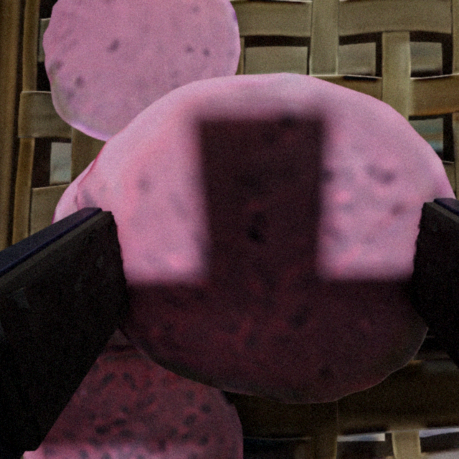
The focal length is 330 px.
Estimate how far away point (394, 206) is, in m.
0.072
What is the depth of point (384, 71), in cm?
14.5
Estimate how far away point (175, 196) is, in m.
0.071
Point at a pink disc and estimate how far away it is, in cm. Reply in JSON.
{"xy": [265, 168], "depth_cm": 6.9}
